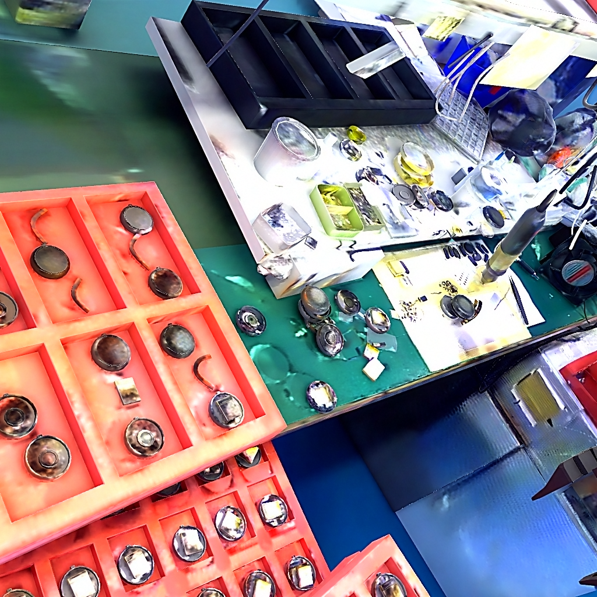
Input: Report the depth value at the watch seen at (320,393). [inches]
Output: Roughly 36.7 inches.
Input: Report the depth value at the electric screwdriver seen at (506,250). [inches]
Output: Roughly 46.8 inches.
Input: Report the depth value at the white roll seen at (487,188). [inches]
Output: Roughly 47.6 inches.
